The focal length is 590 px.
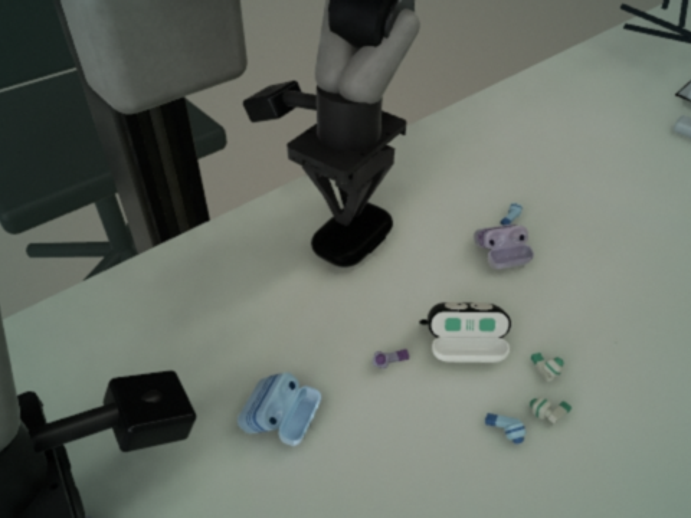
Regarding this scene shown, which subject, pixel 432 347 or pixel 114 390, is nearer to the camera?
pixel 114 390

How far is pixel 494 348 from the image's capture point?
0.512 metres

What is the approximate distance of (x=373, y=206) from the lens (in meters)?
0.625

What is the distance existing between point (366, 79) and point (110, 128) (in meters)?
0.484

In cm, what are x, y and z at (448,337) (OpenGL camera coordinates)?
(9.0, -6.9, -51.2)

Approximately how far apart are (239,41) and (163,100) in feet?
0.362

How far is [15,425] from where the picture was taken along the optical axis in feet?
0.998

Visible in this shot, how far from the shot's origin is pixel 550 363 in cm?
49.3

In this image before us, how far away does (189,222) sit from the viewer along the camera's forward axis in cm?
96.1

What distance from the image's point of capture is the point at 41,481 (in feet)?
1.093

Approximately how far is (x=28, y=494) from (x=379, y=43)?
1.237 feet

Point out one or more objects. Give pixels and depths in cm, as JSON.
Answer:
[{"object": "lavender earbud case", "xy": [501, 242], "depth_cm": 59.3}, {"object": "light blue earbud case", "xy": [297, 410], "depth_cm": 47.4}, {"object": "small white earbud", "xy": [559, 412], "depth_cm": 46.7}, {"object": "black earbud case", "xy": [467, 321], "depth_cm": 50.7}]

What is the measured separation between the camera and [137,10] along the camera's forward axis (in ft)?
1.938

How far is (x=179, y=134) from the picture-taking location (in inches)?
33.43

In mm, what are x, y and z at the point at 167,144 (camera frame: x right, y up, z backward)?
(-245, 159, -838)

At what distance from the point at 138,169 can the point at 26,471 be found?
22.83 inches

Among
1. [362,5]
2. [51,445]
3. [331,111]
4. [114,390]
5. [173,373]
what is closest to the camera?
[51,445]

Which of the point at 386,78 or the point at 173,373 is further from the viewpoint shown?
the point at 386,78
